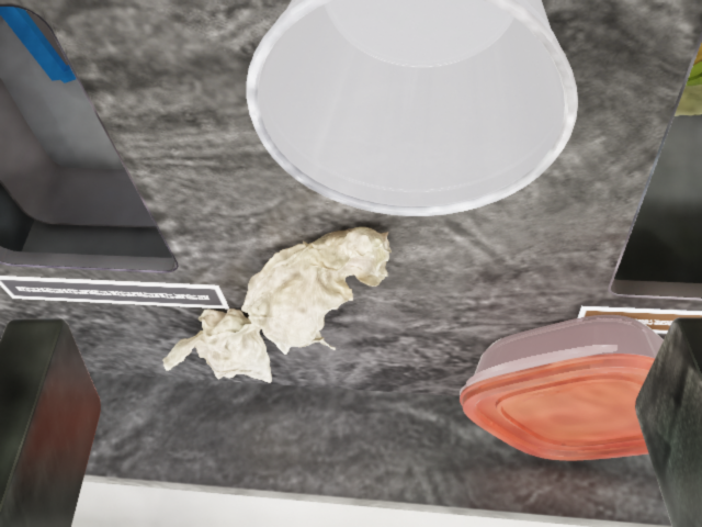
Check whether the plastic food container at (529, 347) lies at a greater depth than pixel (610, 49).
Yes

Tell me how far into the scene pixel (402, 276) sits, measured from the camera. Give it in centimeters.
50.9 cm

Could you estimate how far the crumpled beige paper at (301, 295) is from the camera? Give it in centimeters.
46.4 cm

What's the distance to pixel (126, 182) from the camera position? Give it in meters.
0.844 m

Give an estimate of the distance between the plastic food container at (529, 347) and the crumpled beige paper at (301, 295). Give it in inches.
6.8 in

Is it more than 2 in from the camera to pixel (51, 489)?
Yes

